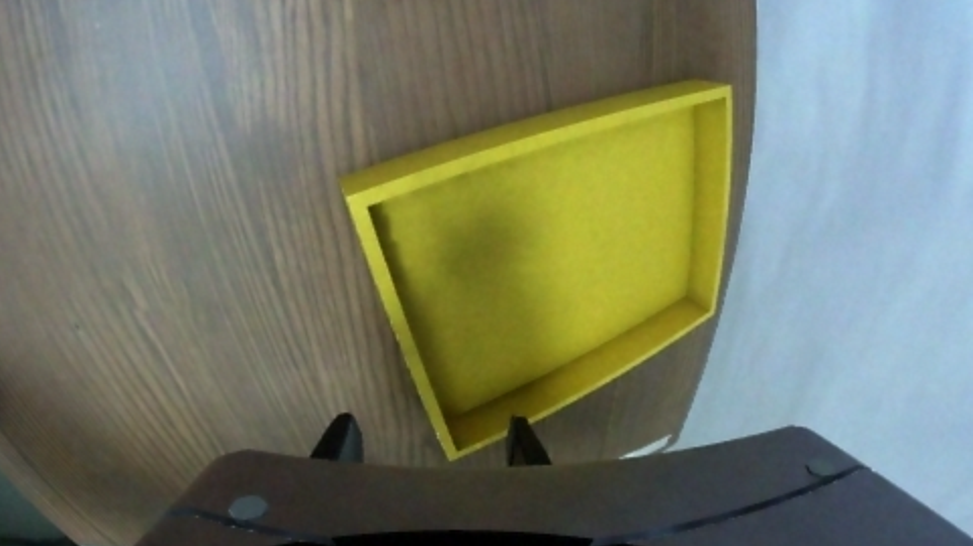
### How far are the fingers' ends from the box at (571, 296)?
0.230 m.

### Point (878, 126) — how far ahead of the fingertips along the approach axis?
0.171 m.

### Work out how far left or right point (878, 126) is from the claw.
Right 0.364 m.

### Sighting down the gripper, is point (292, 201) within 0.05 m of that line? Reply YES or NO.
NO.

### How far is point (840, 79) from the end effector fingertips?
0.419 m.

